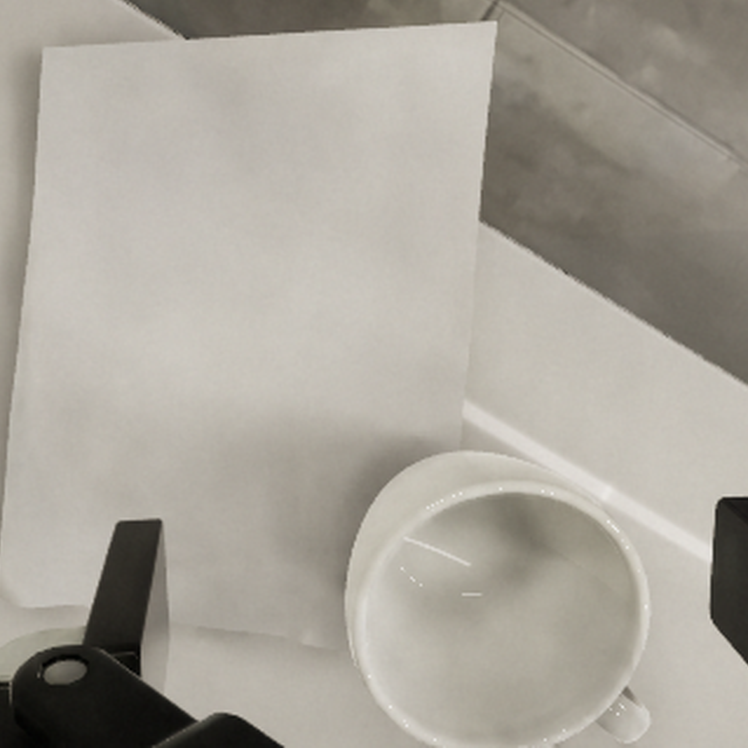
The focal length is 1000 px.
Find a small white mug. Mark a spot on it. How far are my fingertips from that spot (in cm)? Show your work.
Where the fingertips would meet: pixel (425, 530), depth ~ 16.8 cm
Small white mug: pixel (533, 655), depth ~ 23.5 cm
Forward = object depth - fingertip depth = 23.5 - 16.8 = 6.7 cm
Right of the fingertips ~ 3.6 cm
Down from the fingertips ~ 4.5 cm
Straight-line distance = sqrt(forward**2 + right**2 + down**2) = sqrt(6.7**2 + 3.6**2 + 4.5**2) = 8.8 cm
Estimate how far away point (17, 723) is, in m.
0.106
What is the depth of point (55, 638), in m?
0.124
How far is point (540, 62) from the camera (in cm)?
107.4
